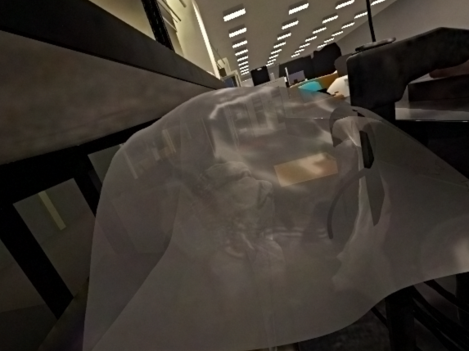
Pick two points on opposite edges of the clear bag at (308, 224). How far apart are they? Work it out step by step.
True size: about 18.9 cm
Edges: (298, 88), (317, 337)
Apparent size = sqrt((317 - 298)^2 + (337 - 88)^2) = 250 px
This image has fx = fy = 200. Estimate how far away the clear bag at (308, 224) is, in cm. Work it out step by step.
Depth = focal length * true size / apparent size = 200 * 18.9 / 250 = 15.1 cm
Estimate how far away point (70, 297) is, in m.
0.761
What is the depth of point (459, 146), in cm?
9.0
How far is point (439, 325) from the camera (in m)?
0.191
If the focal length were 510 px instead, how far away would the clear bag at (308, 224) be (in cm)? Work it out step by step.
Depth = focal length * true size / apparent size = 510 * 18.9 / 250 = 38.6 cm
